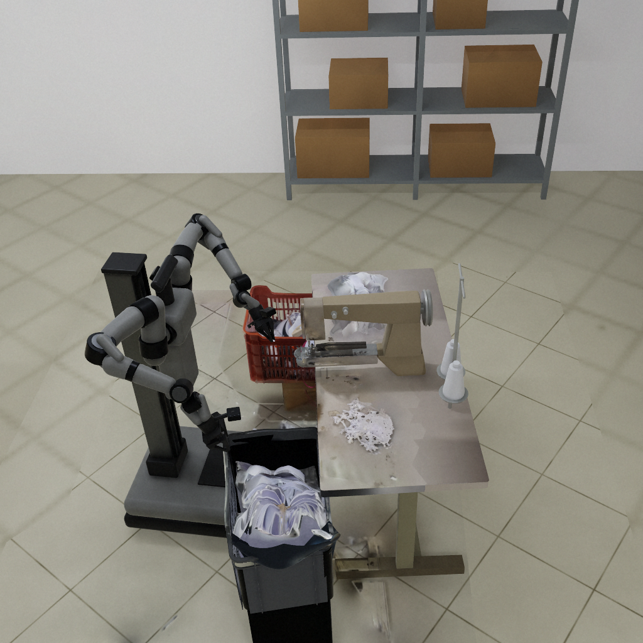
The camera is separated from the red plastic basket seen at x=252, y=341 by 3.36 m.
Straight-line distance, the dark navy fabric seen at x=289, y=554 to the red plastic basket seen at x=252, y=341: 1.24 m.
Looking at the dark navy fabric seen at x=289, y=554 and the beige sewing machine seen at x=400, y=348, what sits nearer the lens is the dark navy fabric.
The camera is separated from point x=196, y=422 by 2.38 m.
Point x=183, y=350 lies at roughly 2.78 m from the camera.
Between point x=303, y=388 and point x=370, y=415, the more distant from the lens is point x=303, y=388.
